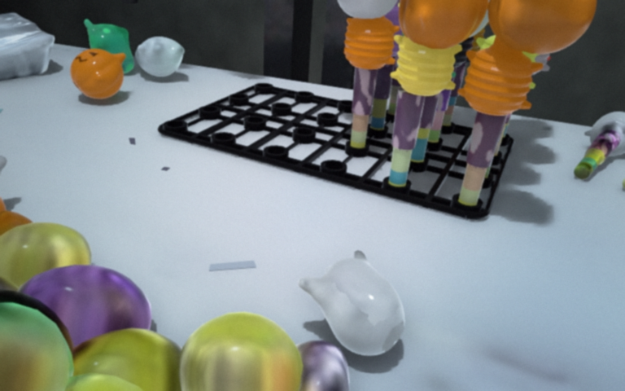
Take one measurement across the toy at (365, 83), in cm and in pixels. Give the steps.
Real size ≈ 7.4 cm
Endpoints: (359, 148), (373, 18)
Size in the image = √((373 − 359)² + (148 − 18)²) = 131 px
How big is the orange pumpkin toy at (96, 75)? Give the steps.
Real size ≈ 3.4 cm
Endpoints: (94, 98), (99, 48)
Size in the image = √((99 − 94)² + (98 − 48)²) = 50 px
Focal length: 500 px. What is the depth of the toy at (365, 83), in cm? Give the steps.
Depth = focal length × real size / size in the image = 500 × 7.4 / 131 = 28.2 cm
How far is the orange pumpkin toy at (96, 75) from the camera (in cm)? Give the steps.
Depth = focal length × real size / size in the image = 500 × 3.4 / 50 = 34.0 cm
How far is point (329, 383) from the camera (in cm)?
13.1
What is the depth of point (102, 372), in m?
0.12
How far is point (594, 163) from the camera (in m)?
0.29
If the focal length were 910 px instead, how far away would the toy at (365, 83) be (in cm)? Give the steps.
Depth = focal length × real size / size in the image = 910 × 7.4 / 131 = 51.4 cm
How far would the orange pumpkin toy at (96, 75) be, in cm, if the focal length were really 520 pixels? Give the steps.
Depth = focal length × real size / size in the image = 520 × 3.4 / 50 = 35.4 cm
